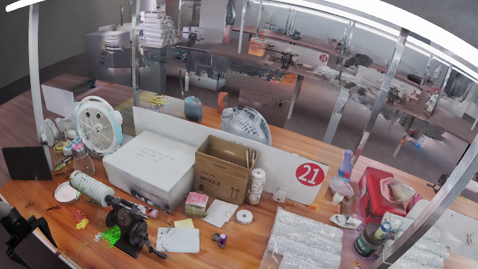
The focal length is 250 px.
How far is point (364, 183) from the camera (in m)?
0.978
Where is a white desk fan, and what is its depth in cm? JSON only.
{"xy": [97, 136], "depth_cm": 90.6}
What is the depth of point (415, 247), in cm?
64.0
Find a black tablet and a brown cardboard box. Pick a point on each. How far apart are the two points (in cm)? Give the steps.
Black tablet: at (31, 170), depth ≈ 77.6 cm
Brown cardboard box: at (221, 172), depth ≈ 81.3 cm
Gap in the image plane ≈ 80.5 cm
Depth gap = 81.3 - 77.6 = 3.7 cm
Distance = sqrt(gap in the image plane^2 + depth gap^2) = sqrt(80.5^2 + 3.7^2) = 80.6 cm
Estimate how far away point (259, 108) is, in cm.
160.6
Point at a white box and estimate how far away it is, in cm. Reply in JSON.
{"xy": [153, 197], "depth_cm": 79.0}
